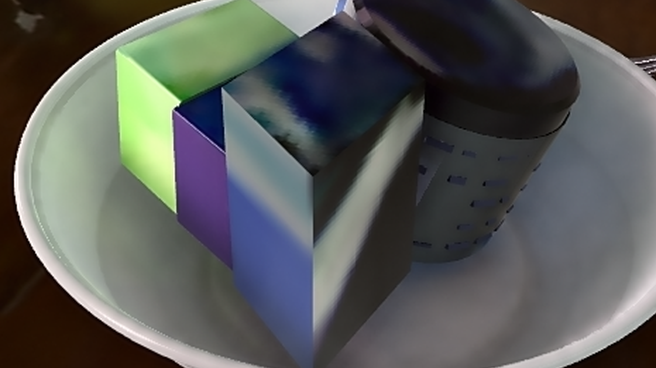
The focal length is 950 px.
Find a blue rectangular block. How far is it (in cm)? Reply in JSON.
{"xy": [340, 168], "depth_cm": 14.5}
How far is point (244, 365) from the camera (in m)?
0.140
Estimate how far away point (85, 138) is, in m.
0.201
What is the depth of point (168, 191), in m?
0.191
